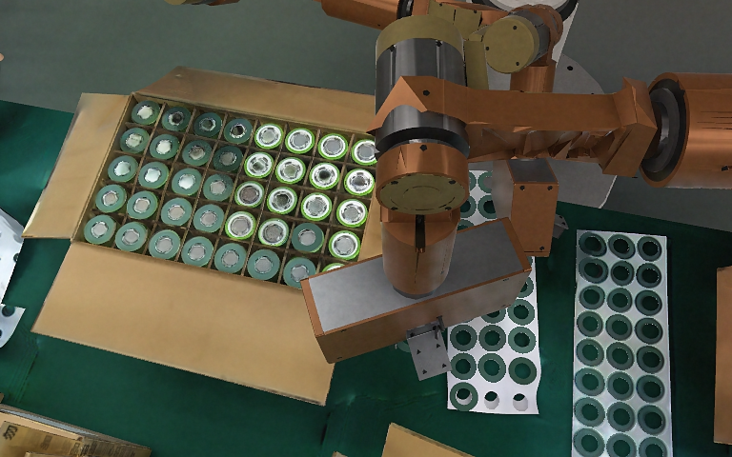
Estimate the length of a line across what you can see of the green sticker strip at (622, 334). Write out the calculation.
True size ~ 24.4 cm
Edge pixels: (622, 232), (622, 439)
Apparent size = 439 - 232 = 207 px
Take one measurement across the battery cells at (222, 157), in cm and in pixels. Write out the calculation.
True size ~ 3.3 cm
Edge pixels: (213, 155), (241, 161)
Apparent size = sqrt((241 - 213)**2 + (161 - 155)**2) = 29 px
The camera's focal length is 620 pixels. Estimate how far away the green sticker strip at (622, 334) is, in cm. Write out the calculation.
Distance from the camera = focal length * true size / apparent size = 620 * 24.4 / 207 = 73.1 cm
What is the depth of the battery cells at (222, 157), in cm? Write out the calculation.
Distance from the camera = focal length * true size / apparent size = 620 * 3.3 / 29 = 70.6 cm
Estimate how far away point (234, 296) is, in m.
0.60
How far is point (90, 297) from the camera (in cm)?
60.5
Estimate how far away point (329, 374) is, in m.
0.56
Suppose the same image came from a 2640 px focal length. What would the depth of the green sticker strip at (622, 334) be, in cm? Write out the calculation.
Distance from the camera = focal length * true size / apparent size = 2640 * 24.4 / 207 = 311.2 cm
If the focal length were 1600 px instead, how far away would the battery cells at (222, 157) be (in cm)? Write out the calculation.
Distance from the camera = focal length * true size / apparent size = 1600 * 3.3 / 29 = 182.1 cm
